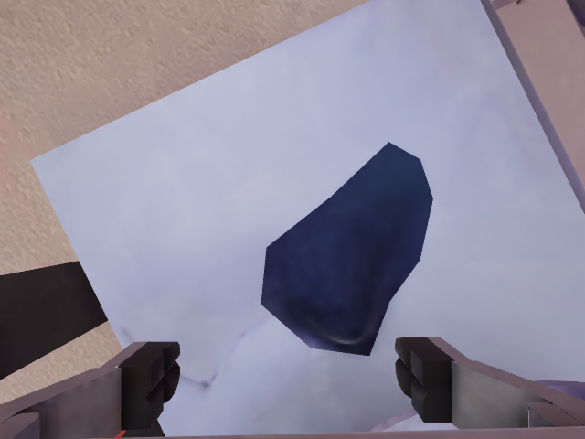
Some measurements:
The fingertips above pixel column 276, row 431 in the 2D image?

Yes.

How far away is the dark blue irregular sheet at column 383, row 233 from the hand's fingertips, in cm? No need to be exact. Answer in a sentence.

From the fingertips, the distance to the dark blue irregular sheet at column 383, row 233 comes to 17 centimetres.

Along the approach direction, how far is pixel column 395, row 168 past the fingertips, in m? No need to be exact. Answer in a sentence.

Pixel column 395, row 168 lies ahead of the gripper tips, along the gripper axis, by 0.14 metres.

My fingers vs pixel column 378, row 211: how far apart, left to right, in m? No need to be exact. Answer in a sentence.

Compared with the fingertips, pixel column 378, row 211 sits off to the side by 0.09 metres right.

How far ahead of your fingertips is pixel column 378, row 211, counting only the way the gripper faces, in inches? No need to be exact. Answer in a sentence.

The gripper's remaining advance to be level with pixel column 378, row 211 is 5 inches.

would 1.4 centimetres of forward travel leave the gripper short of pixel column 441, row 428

yes

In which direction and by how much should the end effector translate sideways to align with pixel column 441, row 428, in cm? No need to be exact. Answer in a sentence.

Lining my fingers up with pixel column 441, row 428 takes a sideways move of 8 centimetres right.

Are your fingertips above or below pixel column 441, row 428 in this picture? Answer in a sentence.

The fingertips appear above pixel column 441, row 428 in the picture.

